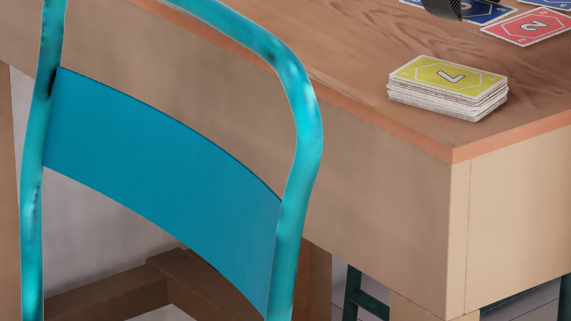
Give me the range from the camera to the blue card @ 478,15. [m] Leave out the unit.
1.68

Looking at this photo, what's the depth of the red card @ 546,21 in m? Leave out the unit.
1.87

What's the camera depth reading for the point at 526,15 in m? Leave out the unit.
1.88

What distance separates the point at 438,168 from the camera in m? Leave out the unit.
1.67

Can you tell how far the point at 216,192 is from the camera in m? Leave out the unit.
1.68

